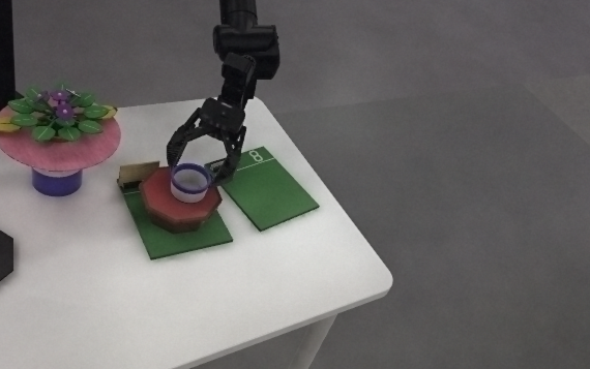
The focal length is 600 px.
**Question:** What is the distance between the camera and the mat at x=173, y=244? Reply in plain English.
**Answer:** It's 105.0cm away.

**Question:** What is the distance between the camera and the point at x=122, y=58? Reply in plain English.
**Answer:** It's 273.1cm away.

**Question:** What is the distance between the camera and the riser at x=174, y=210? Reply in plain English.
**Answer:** It's 103.9cm away.

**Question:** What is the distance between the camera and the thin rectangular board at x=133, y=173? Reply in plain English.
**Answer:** It's 110.4cm away.

